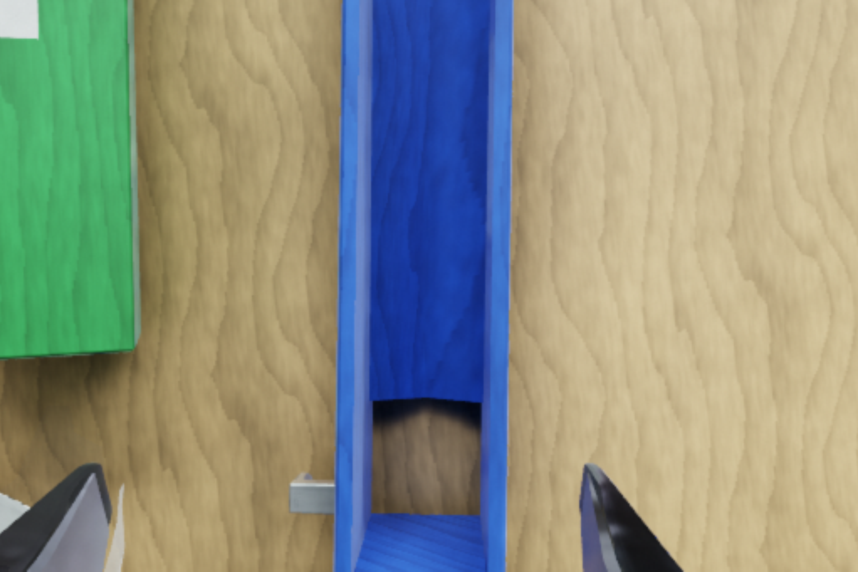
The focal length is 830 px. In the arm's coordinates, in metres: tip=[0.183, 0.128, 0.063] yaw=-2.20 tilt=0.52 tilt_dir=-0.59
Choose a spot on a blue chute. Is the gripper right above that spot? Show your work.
Blue chute: pixel (422, 36)
Spot straight below the gripper: (382, 410)
Gap right in the image ~ 0.007 m
Gap up in the image ~ 0.073 m
Image right, in the arm's axes = (cos(yaw), sin(yaw)) = (cos(-2.20), sin(-2.20)) = (-0.589, -0.808)
Image up, in the arm's axes = (-sin(yaw), cos(yaw)) = (0.808, -0.589)
Move = gap right * image right + gap up * image up = 0.007 * (-0.589, -0.808) + 0.073 * (0.808, -0.589) = (0.055, -0.049) m
New position = tip + move = (0.183, 0.128) + (0.055, -0.049) = (0.238, 0.079) m
Length of the move = sqrt(0.055**2 + (-0.049)**2) = 0.074 m
Lined up (within 0.02 m)? 0.074 >= 0.02, so no
